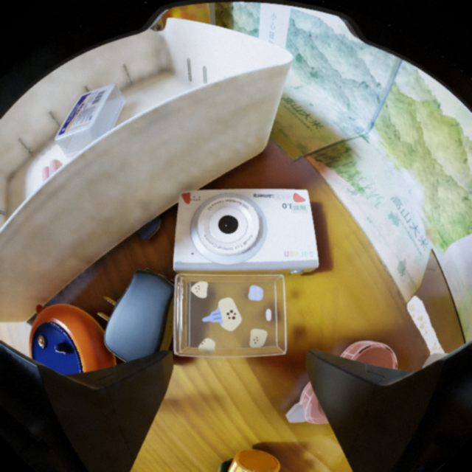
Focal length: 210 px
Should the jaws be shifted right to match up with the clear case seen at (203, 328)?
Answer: No.
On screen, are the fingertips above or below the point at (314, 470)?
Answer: In the image, the fingertips are above the point at (314, 470).
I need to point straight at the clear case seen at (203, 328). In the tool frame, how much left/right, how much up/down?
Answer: It's 0.8 inches left and 0.5 inches up.
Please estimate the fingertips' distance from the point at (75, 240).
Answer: I'd put it at 4.7 inches.
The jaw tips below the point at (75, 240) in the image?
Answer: Yes.
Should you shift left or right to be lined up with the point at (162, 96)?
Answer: Going by the photo, left.
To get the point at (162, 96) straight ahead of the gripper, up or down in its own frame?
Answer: Move the gripper up.
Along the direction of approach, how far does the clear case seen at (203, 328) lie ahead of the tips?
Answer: Roughly 0.6 inches ahead of the tips.
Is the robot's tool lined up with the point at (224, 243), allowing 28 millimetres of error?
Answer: No.
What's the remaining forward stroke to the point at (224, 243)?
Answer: The point at (224, 243): 1.3 inches.
